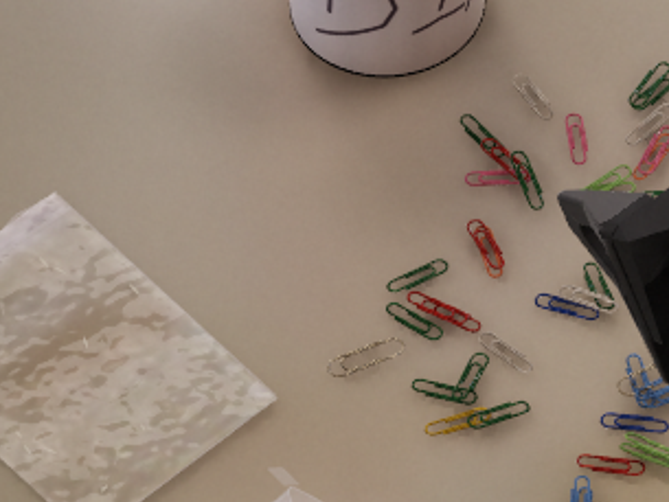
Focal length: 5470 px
Relative to the camera, the surface at column 630, row 435 sits at a depth of 2.16 meters.
Relative to the camera, the clear plastic zip bag seen at column 104, row 375 sits at a depth of 2.19 meters.
Out of the surface at column 665, row 294 and the surface at column 400, row 66, closest to the camera is the surface at column 665, row 294.
The surface at column 380, row 73 appears at a camera distance of 2.28 meters.
